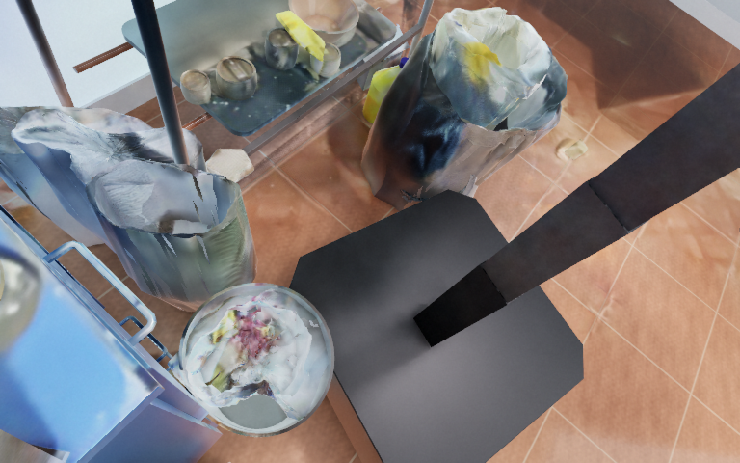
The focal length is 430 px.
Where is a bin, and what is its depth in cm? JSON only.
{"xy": [244, 358], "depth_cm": 84.8}
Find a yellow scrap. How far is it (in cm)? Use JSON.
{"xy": [305, 40], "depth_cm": 111.2}
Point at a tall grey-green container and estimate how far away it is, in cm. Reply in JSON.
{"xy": [201, 236], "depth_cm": 74.5}
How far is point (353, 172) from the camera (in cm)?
149.2
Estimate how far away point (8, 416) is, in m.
0.251
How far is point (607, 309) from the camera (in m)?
1.496
